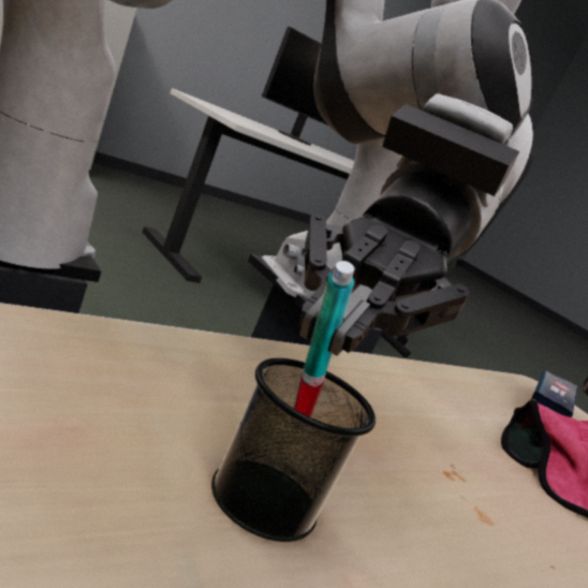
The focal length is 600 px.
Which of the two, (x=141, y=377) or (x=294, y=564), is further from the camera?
(x=141, y=377)

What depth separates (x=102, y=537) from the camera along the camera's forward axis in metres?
0.339

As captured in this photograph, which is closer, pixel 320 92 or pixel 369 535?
pixel 369 535

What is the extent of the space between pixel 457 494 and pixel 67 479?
1.212ft

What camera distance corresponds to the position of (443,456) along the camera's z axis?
63.4 centimetres

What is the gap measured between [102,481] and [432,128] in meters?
0.334

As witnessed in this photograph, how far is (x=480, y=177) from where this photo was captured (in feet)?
1.412

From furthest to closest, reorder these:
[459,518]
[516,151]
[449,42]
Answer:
[459,518] → [449,42] → [516,151]

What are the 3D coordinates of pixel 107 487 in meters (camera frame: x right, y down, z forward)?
(-0.122, 0.127, 0.380)

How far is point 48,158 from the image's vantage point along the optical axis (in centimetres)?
60.8

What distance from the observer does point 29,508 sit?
0.337 m

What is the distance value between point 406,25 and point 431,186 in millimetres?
147

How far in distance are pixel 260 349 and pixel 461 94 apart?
1.156 feet

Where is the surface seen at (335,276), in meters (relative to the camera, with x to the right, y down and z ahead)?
(0.024, -0.010, 0.350)

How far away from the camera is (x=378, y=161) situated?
87.7 cm

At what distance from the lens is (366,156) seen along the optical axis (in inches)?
34.97

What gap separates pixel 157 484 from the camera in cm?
40.3
